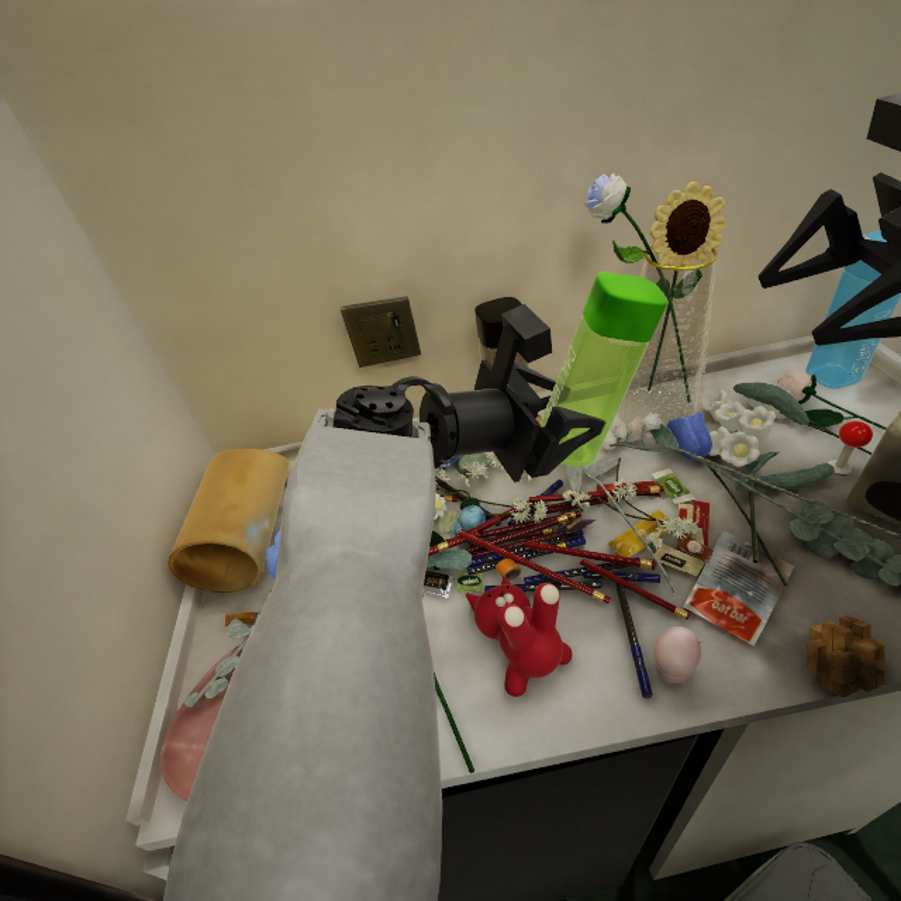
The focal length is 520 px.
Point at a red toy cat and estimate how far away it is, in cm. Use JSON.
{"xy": [493, 617], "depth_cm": 50.6}
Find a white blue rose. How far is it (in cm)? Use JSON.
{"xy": [613, 196], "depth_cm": 53.5}
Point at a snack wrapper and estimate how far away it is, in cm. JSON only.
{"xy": [746, 613], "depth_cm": 50.7}
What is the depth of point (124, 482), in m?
0.536
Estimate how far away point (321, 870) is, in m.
0.169
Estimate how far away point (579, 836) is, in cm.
68.4
